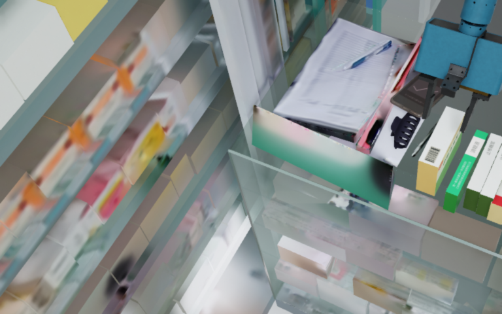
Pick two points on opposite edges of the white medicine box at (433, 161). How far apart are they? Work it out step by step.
Actual size: about 16.4 cm
Opposite edges: (420, 190), (459, 110)
Apparent size = sqrt((459 - 420)^2 + (190 - 110)^2) = 89 px
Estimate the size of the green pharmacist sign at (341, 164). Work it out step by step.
Actual size: about 30.6 cm
Opposite edges: (253, 122), (392, 189)
Apparent size = sqrt((392 - 253)^2 + (189 - 122)^2) = 154 px
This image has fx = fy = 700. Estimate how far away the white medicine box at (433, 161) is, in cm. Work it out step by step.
Distance from the camera = focal length * actual size / apparent size = 700 * 16.4 / 89 = 129.0 cm
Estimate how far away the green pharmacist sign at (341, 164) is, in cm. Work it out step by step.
Distance from the camera = focal length * actual size / apparent size = 700 * 30.6 / 154 = 139.1 cm
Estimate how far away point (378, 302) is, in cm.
166.9
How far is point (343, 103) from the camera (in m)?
1.427
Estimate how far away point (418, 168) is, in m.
1.254
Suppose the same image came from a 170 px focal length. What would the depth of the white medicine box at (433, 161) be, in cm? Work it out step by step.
Distance from the camera = focal length * actual size / apparent size = 170 * 16.4 / 89 = 31.3 cm
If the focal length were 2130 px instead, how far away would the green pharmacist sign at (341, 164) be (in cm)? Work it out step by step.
Distance from the camera = focal length * actual size / apparent size = 2130 * 30.6 / 154 = 423.2 cm
